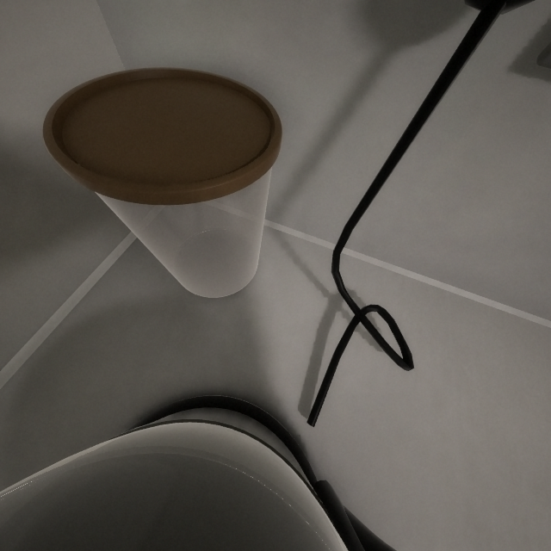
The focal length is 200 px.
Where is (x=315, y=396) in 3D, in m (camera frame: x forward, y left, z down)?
(0.170, -0.034, 0.103)

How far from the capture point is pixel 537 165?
12.2 centimetres

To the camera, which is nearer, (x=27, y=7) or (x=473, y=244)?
(x=27, y=7)

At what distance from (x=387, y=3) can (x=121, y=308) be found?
0.881ft

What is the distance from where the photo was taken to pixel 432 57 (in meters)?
0.10

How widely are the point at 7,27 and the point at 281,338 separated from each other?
0.25 meters

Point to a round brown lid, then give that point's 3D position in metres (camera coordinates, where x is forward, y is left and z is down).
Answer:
(171, 161), at (0.086, 0.045, -0.049)

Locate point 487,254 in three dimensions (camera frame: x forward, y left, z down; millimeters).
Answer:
(182, -194, -19)

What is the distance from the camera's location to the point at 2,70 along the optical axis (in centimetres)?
10.5

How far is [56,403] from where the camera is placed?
15.0 cm

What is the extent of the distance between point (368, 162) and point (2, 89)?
0.22 meters

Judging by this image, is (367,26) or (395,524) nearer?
(367,26)

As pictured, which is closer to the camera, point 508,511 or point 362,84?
point 362,84

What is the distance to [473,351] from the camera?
20.3 centimetres

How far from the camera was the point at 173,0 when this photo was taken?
4.61 inches

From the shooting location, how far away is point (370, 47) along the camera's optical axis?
106 millimetres

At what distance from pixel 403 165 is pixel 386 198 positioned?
0.03 metres

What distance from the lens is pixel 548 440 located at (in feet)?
0.57
